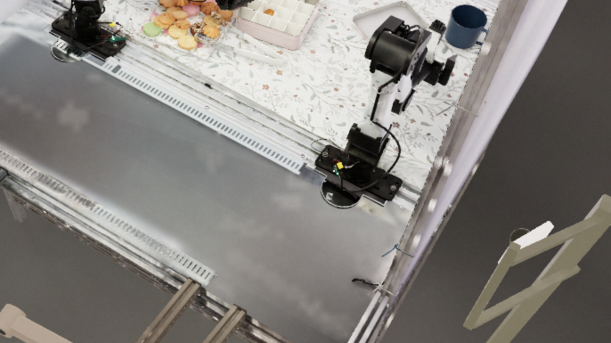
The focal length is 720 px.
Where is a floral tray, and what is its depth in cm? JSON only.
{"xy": [163, 38], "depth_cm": 191.2}
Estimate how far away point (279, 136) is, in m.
1.75
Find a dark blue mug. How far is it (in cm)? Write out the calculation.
Position in the image: (459, 30)
Endpoints: (460, 48), (474, 6)
Size in pixels = √((474 − 460)² + (48 − 6)²) = 44 px
Physical size ≈ 12.2 cm
Depth = focal length × physical size / size in pixels = 720 × 12.2 / 44 = 199.6 cm
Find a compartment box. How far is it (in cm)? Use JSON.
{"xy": [298, 4], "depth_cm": 196.2}
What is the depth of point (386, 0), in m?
2.08
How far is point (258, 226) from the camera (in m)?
1.59
